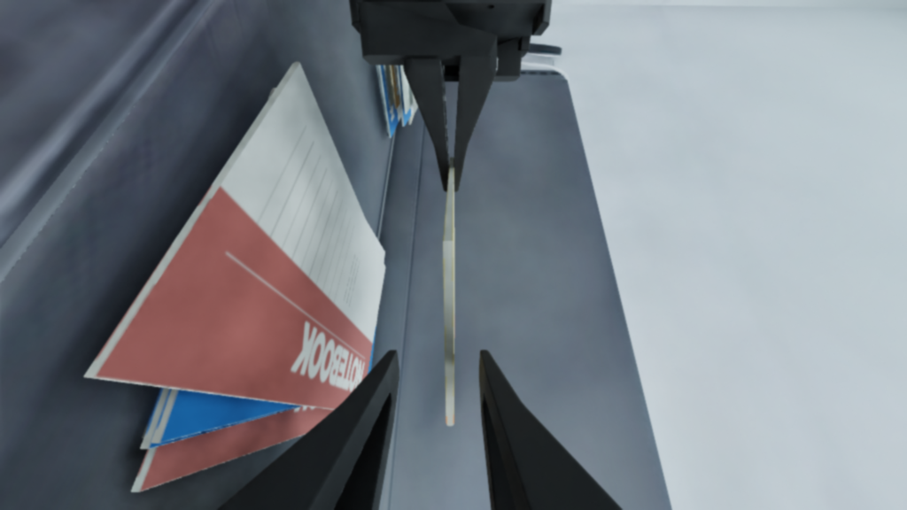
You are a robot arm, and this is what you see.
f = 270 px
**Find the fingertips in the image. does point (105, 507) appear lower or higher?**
In the image, point (105, 507) appears lower than the fingertips.

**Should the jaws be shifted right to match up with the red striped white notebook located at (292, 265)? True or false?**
false

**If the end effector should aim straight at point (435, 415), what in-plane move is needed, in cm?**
Jog 1.6 centimetres left and 23.2 centimetres down.

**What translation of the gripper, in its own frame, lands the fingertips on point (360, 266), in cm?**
The gripper should go 8.7 centimetres left, 4.7 centimetres down and 15.7 centimetres forward.

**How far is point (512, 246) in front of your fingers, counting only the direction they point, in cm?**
I'd say 30.4 centimetres.

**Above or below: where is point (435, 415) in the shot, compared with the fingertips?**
Point (435, 415) appears below the fingertips in the shot.

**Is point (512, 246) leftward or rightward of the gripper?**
right

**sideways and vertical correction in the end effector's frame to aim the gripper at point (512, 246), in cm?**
You'd move 9.7 centimetres right and 9.5 centimetres down.

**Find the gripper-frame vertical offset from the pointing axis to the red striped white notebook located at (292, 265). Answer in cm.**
The gripper should go 1.1 centimetres up.

